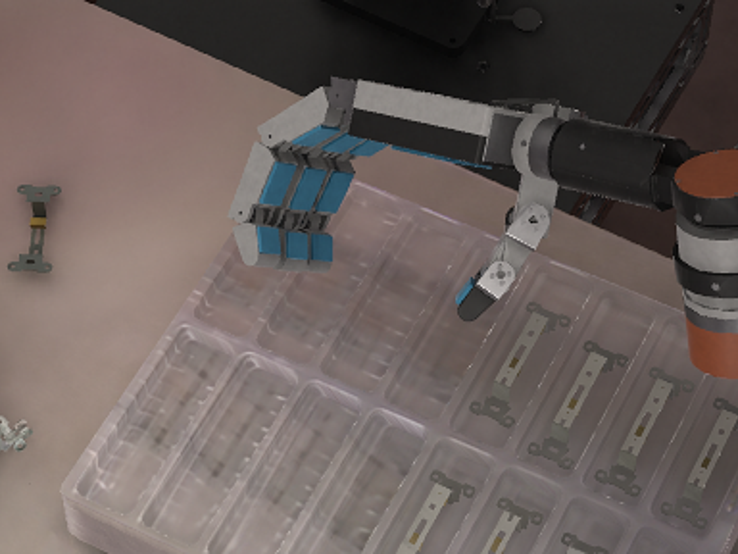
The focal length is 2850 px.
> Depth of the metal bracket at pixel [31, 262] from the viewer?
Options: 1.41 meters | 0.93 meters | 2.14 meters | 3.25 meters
2.14 meters
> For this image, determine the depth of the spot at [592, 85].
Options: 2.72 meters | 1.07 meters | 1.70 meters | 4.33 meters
2.72 meters
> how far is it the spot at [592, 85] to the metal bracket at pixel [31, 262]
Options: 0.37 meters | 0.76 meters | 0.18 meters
0.76 meters
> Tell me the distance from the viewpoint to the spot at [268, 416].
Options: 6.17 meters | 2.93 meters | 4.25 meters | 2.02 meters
2.02 meters
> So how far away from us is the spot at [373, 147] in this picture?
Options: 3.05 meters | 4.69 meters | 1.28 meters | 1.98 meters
1.98 meters
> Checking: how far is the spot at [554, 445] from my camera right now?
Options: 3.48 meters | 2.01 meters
2.01 meters
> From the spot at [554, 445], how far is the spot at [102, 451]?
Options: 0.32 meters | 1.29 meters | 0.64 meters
0.32 meters
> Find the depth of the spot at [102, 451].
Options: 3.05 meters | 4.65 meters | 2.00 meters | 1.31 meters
2.00 meters
